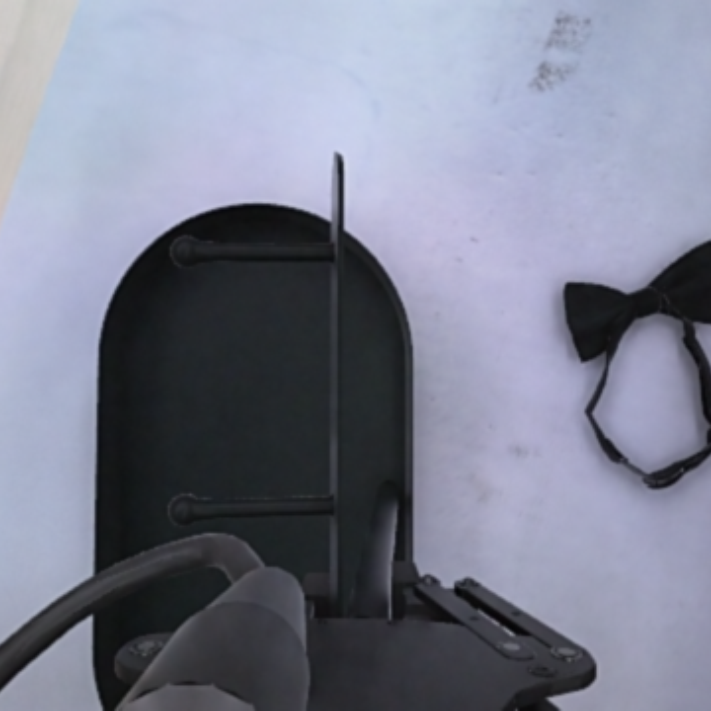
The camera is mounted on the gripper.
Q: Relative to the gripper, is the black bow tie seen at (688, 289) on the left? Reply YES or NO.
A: NO.
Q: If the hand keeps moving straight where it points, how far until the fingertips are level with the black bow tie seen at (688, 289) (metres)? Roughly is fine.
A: 0.18 m.
